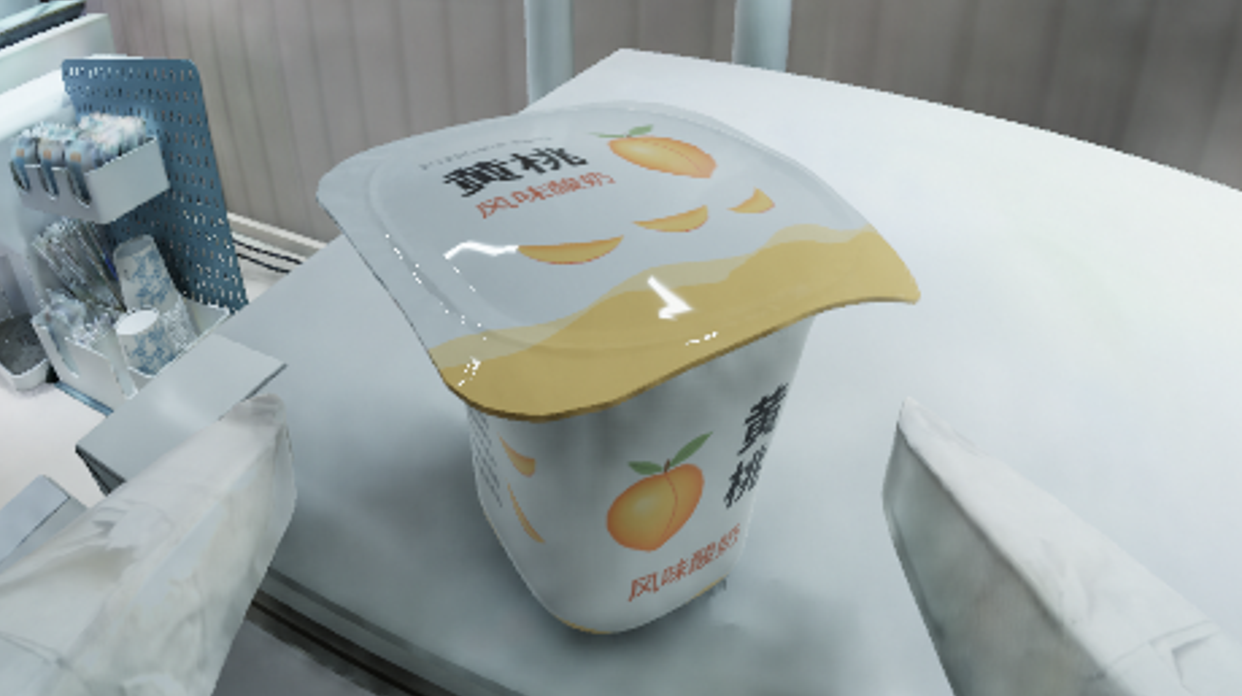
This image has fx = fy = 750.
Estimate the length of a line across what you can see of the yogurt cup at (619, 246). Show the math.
True span ≈ 6.8 cm
Endpoints: (546, 110), (755, 500)
Apparent span = √((755 − 546)² + (500 − 110)²) = 442 px
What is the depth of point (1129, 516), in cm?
12.0
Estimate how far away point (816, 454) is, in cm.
14.0
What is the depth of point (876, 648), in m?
0.10
